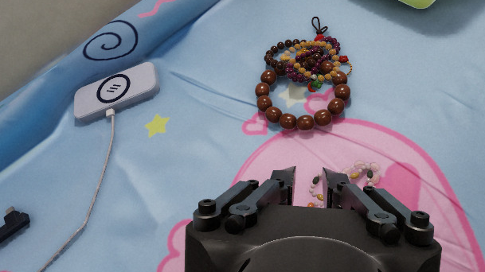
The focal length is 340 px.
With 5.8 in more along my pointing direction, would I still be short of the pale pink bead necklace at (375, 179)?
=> no
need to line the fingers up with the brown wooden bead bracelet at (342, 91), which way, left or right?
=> right
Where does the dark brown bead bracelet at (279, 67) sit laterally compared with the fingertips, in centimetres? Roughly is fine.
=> left 3
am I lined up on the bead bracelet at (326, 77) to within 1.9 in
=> no
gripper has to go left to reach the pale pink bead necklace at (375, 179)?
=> no
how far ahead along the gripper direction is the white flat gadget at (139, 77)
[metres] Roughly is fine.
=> 0.17
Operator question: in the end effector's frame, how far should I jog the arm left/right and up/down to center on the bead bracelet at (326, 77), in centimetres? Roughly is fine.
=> right 2 and up 6
